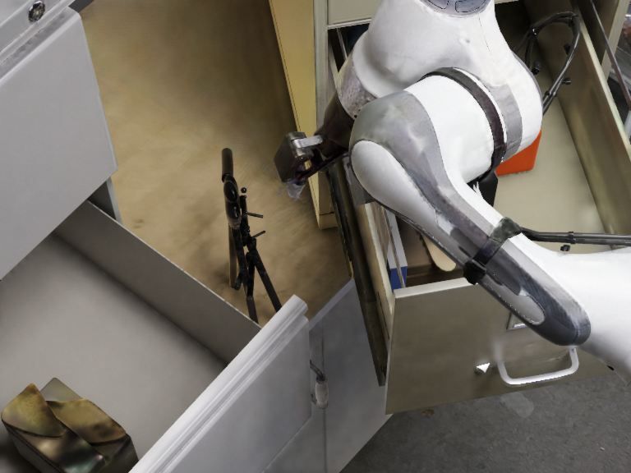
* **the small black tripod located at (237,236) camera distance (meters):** 1.66
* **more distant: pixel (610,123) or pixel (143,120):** pixel (143,120)
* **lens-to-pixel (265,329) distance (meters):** 1.39
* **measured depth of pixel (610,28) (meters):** 1.59
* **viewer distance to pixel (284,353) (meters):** 1.43
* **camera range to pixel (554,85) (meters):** 1.17
